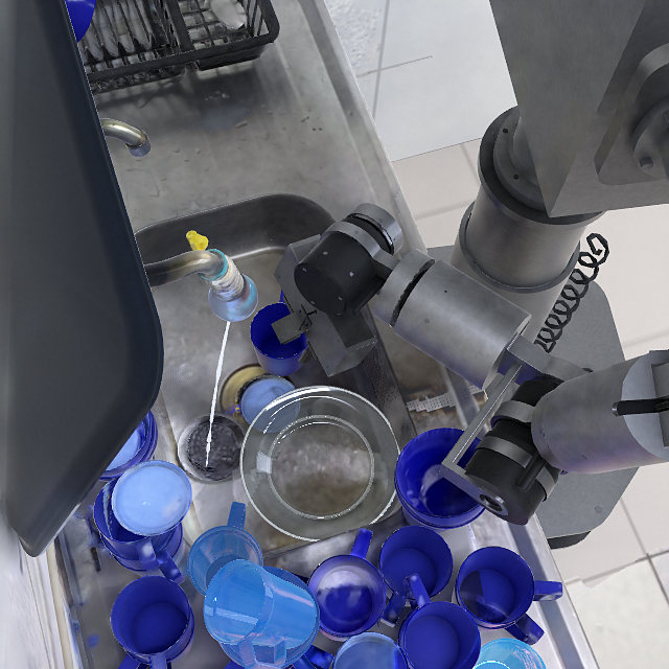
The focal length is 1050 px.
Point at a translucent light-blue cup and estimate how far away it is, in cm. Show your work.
Pixel: (236, 596)
Edges: (215, 574), (294, 647)
Size in pixels = √((294 − 215)² + (647 − 574)²) = 108 px
Actual size ≈ 10.8 cm
Depth = focal length × actual size / size in pixels = 1050 × 10.8 / 108 = 105.0 cm
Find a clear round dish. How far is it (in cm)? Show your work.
Pixel: (337, 446)
Edges: (243, 486), (393, 435)
Size in pixels = √((393 − 243)² + (486 − 435)²) = 158 px
Actual size ≈ 20.6 cm
Depth = focal length × actual size / size in pixels = 1050 × 20.6 / 158 = 136.9 cm
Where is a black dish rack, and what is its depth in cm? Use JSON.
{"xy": [210, 55], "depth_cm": 139.5}
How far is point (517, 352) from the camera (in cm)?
98.0
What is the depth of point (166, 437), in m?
1.39
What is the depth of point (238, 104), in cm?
147.4
